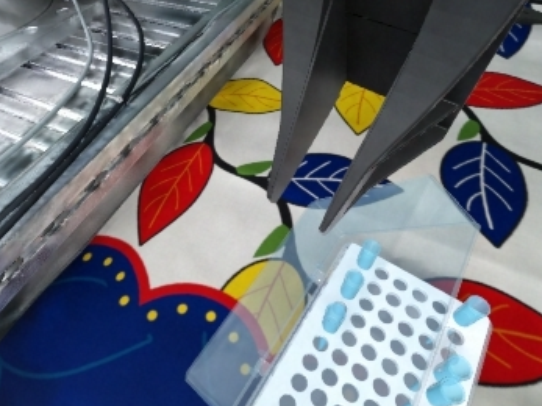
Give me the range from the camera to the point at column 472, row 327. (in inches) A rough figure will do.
Around 8 inches.
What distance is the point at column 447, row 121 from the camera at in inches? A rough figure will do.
Around 6 inches.
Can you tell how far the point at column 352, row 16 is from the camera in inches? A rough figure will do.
Around 5 inches.
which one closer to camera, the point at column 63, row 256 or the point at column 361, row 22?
The point at column 361, row 22.
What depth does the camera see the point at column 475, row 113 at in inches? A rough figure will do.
Around 15 inches.
